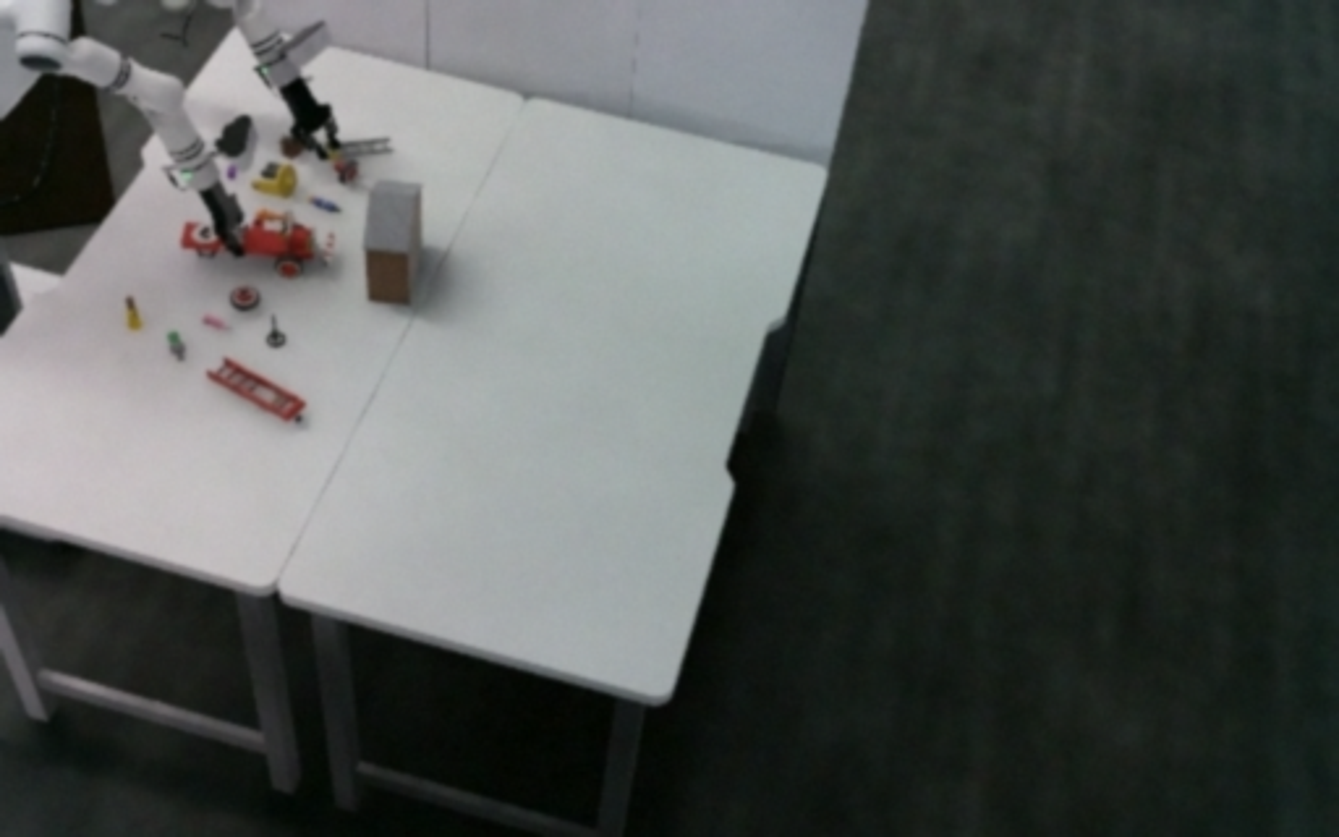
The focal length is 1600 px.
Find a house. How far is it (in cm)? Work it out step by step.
Location: (390, 249)
Opposite edges: (393, 181), (393, 302)
Span in the image = 302 − 181 = 121 px
Real span ≈ 20.2 cm
Distance from the camera = focal length × real span / span in the image = 1600 × 20.2 / 121 = 267.1 cm
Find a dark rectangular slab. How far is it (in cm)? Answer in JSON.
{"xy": [79, 126], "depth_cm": 395.7}
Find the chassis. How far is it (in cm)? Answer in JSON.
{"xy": [291, 236], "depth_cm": 267.6}
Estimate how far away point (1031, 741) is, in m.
3.129
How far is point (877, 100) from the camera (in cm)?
436.2
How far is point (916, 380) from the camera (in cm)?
371.3
